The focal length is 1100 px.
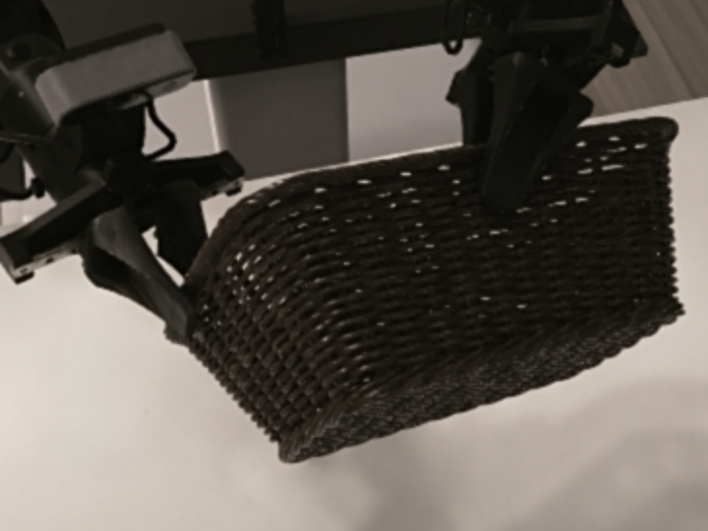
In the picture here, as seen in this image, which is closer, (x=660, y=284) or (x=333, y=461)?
(x=660, y=284)

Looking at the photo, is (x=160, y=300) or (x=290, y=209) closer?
(x=290, y=209)

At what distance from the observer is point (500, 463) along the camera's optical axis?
2.849ft

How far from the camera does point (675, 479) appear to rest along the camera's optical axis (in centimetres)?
85.6

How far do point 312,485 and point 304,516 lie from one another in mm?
27

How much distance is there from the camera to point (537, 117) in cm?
57.7

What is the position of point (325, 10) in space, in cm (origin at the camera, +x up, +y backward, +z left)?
(26.2, -115.4, 2.8)

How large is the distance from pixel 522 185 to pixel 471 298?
66mm

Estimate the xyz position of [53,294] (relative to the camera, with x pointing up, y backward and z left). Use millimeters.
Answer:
(-26, -978, 259)

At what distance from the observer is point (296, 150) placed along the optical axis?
4.487 feet

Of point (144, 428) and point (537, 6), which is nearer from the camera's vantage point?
point (537, 6)

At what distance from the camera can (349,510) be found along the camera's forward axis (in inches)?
33.35

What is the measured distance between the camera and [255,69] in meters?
1.172

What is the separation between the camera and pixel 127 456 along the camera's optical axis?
88.1 cm

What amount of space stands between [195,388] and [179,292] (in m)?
0.337

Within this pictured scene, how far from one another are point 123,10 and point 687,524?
746mm

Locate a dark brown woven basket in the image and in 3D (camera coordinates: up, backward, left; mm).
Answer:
(275, 368), at (-53, -567, 40)

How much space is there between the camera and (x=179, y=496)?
858 millimetres
